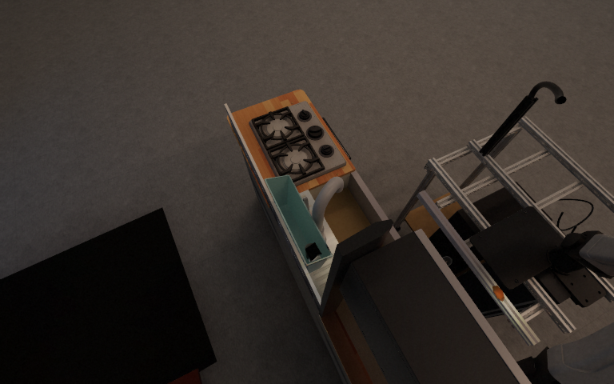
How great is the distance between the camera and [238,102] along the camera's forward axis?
1756mm

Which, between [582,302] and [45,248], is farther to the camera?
[45,248]

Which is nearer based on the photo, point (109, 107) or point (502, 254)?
point (502, 254)

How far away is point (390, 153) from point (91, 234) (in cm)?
149.5

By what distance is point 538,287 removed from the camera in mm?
676

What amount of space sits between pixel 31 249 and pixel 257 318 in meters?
1.074

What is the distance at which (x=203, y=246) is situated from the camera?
1.348 metres

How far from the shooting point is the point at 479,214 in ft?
2.481

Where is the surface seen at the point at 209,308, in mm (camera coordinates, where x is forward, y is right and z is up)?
(1224, -399, -473)

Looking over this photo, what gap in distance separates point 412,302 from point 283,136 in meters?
0.739

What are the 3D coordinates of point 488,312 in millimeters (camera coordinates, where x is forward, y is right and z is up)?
(917, 555, -367)

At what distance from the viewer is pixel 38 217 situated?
141.8 centimetres

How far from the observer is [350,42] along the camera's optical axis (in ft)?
6.583

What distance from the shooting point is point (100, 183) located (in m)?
1.503

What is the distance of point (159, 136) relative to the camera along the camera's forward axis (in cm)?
164.2

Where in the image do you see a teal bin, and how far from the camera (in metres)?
(299, 220), 0.748 metres

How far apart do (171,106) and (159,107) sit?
6.8cm

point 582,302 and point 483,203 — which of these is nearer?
point 582,302

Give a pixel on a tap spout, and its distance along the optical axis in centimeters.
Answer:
(324, 194), 61.2 centimeters
